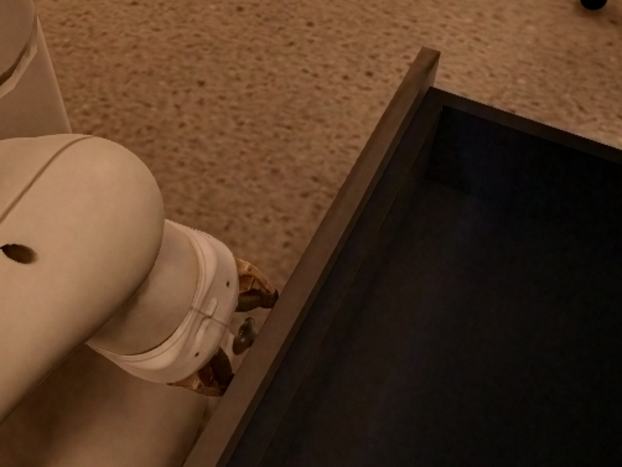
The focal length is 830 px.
- the point at <543, 244> camera distance (millimetres): 744
- the point at <202, 398> camera range (millimetres): 833
- d(the point at <543, 244>, the point at <563, 211>) (millimetres): 34
